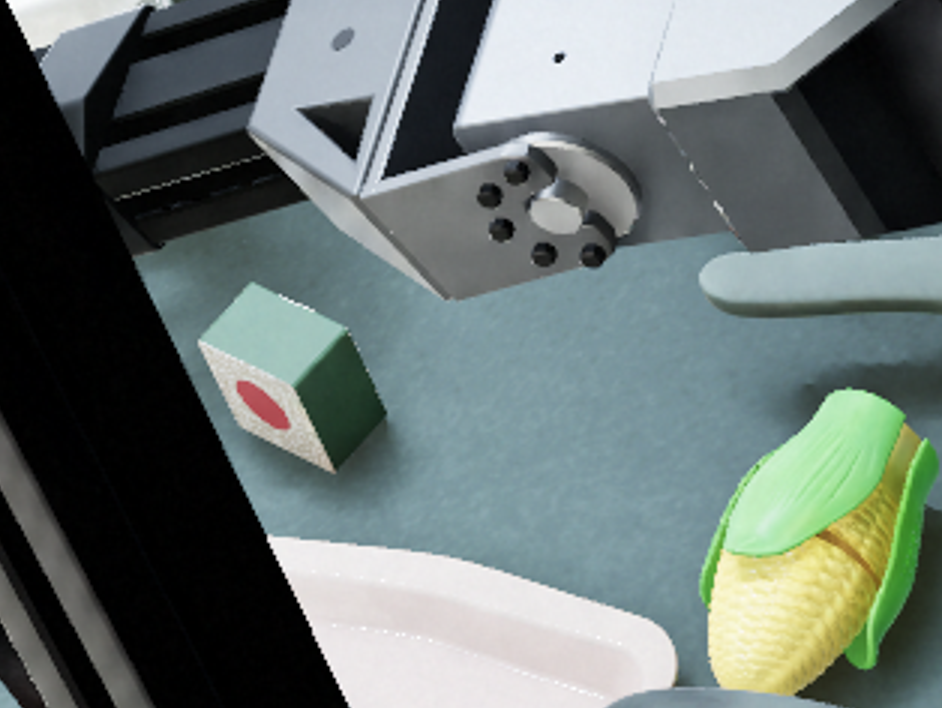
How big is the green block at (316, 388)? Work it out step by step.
True size ≈ 5.1 cm
Edge pixels: (205, 333), (380, 420)
Apparent size = √((380 − 205)² + (420 − 333)²) = 195 px
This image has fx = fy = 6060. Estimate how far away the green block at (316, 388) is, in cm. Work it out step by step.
Distance from the camera = focal length × true size ÷ apparent size = 6060 × 5.1 ÷ 195 = 158.5 cm
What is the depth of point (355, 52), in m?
1.024
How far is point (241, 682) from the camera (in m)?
0.588
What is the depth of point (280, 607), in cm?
58.0
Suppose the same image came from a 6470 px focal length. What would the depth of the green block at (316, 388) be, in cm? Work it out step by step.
Distance from the camera = focal length × true size ÷ apparent size = 6470 × 5.1 ÷ 195 = 169.2 cm
